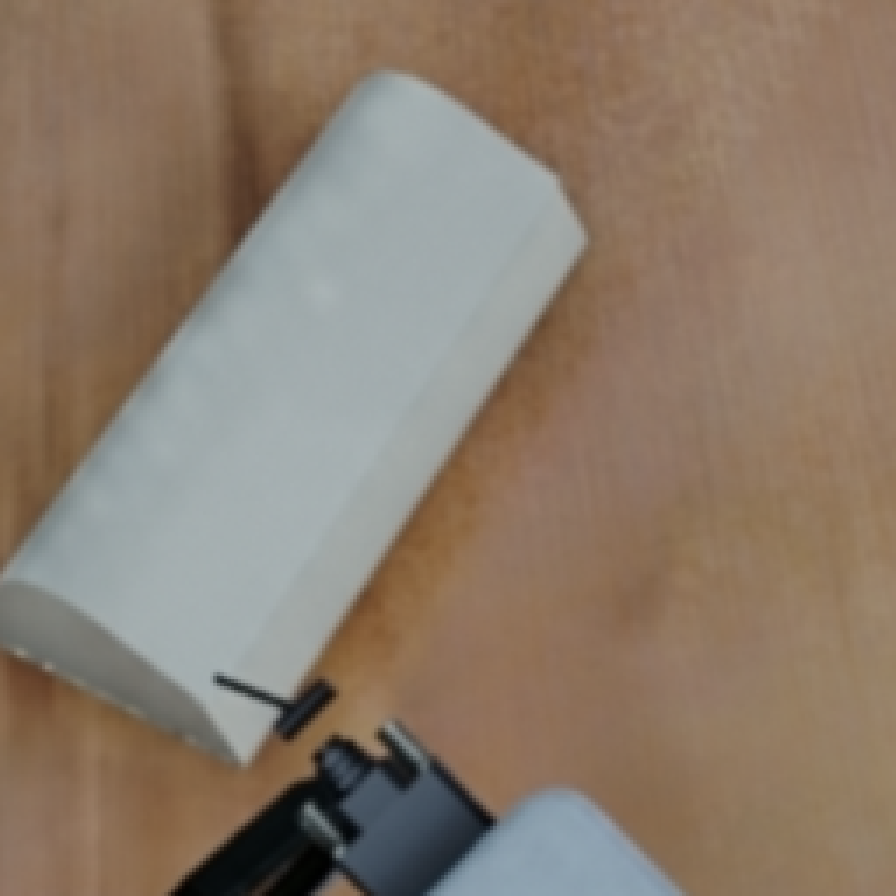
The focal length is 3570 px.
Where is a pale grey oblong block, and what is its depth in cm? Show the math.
Position in the image: (225, 481)
Opposite edges: (175, 339), (419, 498)
Size in pixels = √((419 − 175)² + (498 − 339)²) = 291 px
Physical size ≈ 6.6 cm
Distance = focal length × physical size ÷ size in pixels = 3570 × 6.6 ÷ 291 = 81.0 cm
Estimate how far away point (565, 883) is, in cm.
53.0
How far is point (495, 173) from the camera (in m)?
0.84
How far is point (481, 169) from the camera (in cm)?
83.7
